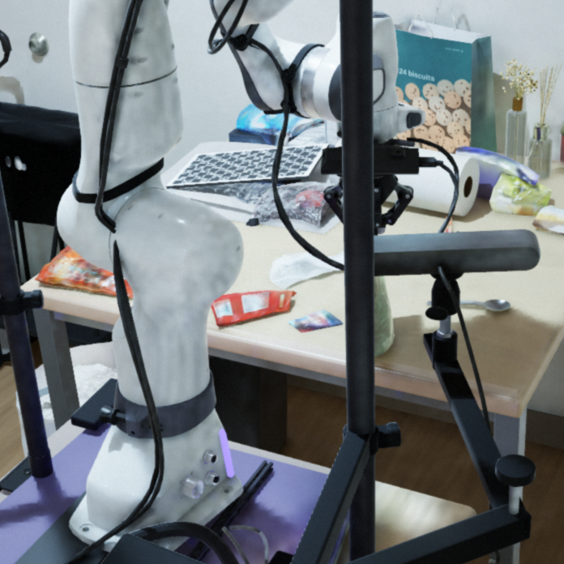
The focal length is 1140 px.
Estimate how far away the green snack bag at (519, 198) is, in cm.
214.6
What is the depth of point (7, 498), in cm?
145.5
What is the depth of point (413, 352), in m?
1.73
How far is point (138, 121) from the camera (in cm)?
116.9
